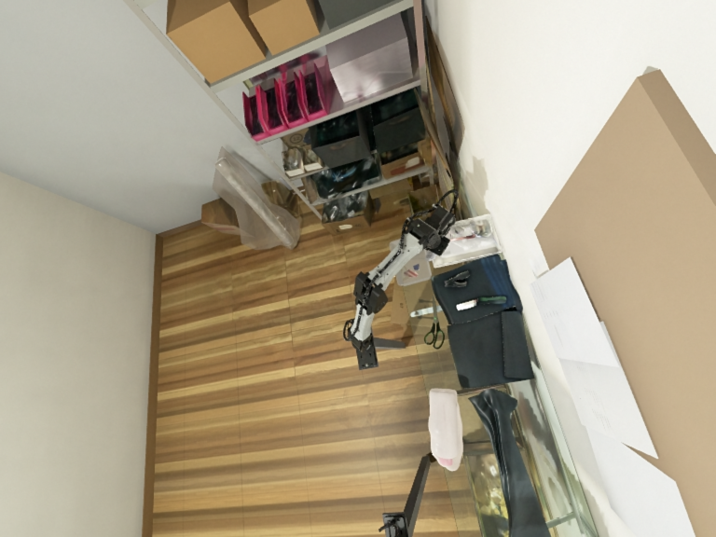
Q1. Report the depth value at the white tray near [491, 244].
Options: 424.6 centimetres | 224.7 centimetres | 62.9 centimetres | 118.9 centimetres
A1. 118.9 centimetres

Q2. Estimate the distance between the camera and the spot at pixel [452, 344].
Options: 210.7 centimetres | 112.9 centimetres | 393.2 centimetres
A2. 112.9 centimetres

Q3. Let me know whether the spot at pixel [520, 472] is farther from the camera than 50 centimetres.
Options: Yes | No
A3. Yes

